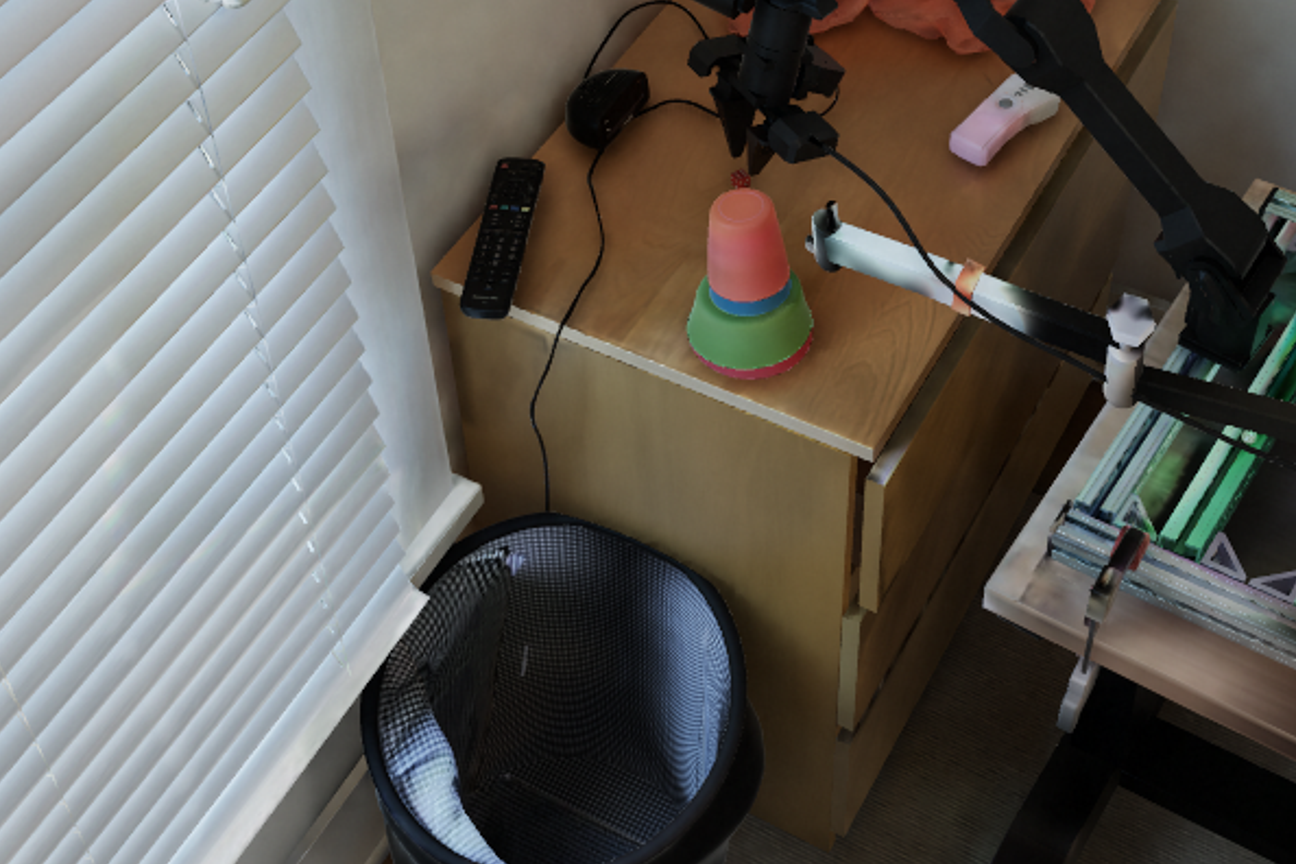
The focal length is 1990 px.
Distance of the laundry hamper located at [520, 747] relative to the green bowl located at [784, 328]? Round it. Tell me briefly.
Answer: Best guess: 3 ft.
Tell me if the red cup located at [764, 271] is wider than 0.3 ft.
Answer: no
what depth is the black remote located at [496, 300] at
Round it. Tell me briefly.
Answer: About 6 ft.
Out of the laundry hamper located at [520, 747] and the red cup located at [764, 271], which is closer in? Tell me briefly.
Answer: The red cup, it seems.
